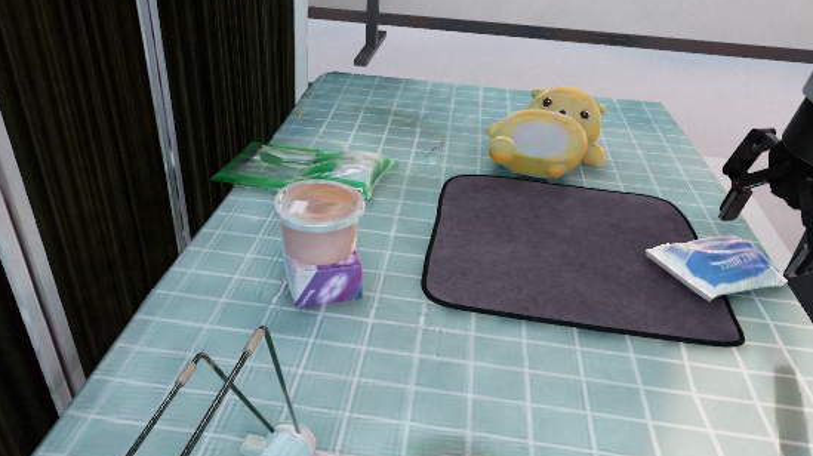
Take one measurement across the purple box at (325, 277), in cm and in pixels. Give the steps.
Real size ≈ 7.7 cm
Opposite edges: (285, 277), (362, 277)
Size in the image = 362 − 285 = 77 px
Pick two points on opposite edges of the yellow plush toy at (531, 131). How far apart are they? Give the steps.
Real size ≈ 15.3 cm
Opposite edges: (486, 131), (599, 131)
Size in the image = 599 − 486 = 113 px
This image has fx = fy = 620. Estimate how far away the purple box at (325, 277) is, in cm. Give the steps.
Depth = focal length × real size ÷ size in the image = 620 × 7.7 ÷ 77 = 62.0 cm
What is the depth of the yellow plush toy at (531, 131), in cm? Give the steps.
Depth = focal length × real size ÷ size in the image = 620 × 15.3 ÷ 113 = 83.9 cm
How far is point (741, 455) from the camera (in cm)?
47.6
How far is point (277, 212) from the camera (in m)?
0.560
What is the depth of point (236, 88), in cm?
136.3
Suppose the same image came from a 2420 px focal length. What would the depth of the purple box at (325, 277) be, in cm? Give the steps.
Depth = focal length × real size ÷ size in the image = 2420 × 7.7 ÷ 77 = 242.0 cm
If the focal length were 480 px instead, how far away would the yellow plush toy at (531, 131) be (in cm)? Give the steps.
Depth = focal length × real size ÷ size in the image = 480 × 15.3 ÷ 113 = 65.0 cm
